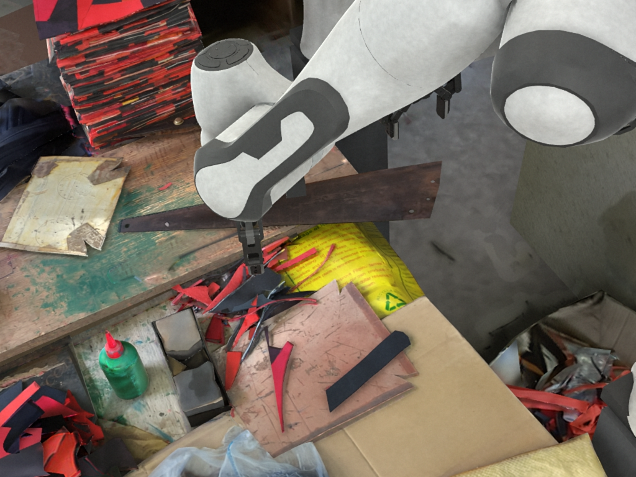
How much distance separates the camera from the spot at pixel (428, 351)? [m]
1.23 meters
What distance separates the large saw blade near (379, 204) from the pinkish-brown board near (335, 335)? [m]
0.25 meters
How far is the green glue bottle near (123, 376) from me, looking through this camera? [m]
1.20 meters
